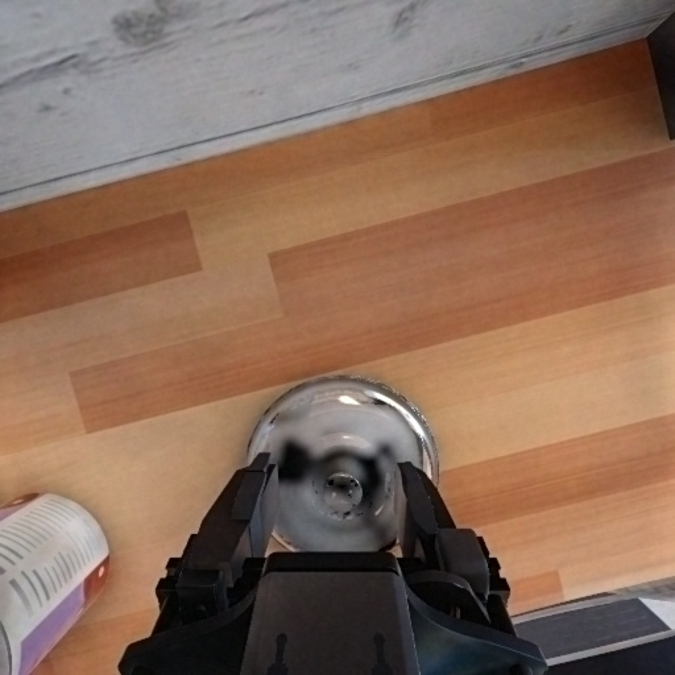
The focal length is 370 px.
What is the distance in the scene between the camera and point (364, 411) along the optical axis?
0.163 metres

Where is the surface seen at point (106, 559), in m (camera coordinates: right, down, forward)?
(-0.108, 0.104, 0.175)

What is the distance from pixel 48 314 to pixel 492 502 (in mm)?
224

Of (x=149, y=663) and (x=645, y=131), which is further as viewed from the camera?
(x=645, y=131)

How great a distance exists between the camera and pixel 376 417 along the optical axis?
0.163 m

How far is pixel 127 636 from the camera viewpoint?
0.179 m

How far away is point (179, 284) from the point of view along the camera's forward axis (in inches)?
6.72

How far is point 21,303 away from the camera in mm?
171

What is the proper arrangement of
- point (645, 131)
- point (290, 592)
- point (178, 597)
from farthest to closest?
1. point (645, 131)
2. point (178, 597)
3. point (290, 592)

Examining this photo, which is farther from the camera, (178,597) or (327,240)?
(327,240)

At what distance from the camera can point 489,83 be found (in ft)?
0.544

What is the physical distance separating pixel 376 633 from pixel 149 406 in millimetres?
146

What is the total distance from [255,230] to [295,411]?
0.084 meters

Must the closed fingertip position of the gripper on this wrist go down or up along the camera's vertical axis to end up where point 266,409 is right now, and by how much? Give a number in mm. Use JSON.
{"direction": "up", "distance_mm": 24}

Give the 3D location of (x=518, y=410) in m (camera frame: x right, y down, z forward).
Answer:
(0.084, 0.034, 0.173)

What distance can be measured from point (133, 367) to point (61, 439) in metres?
0.049

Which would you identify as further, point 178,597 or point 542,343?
point 542,343

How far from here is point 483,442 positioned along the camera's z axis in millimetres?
174

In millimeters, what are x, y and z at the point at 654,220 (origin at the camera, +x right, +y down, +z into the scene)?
(143, -53, 169)

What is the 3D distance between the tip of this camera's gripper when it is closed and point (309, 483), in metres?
0.018

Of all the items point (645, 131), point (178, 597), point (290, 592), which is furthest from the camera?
point (645, 131)

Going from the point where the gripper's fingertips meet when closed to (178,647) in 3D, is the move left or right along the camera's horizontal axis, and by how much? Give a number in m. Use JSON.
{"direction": "left", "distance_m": 0.036}

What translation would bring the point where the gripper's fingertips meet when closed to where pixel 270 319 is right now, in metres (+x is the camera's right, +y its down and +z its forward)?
(-0.030, -0.065, 0.023)

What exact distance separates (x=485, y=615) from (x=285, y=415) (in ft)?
0.326

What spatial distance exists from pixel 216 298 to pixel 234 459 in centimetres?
7.5

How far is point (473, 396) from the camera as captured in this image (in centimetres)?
17.3

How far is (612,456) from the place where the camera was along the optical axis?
6.85 inches
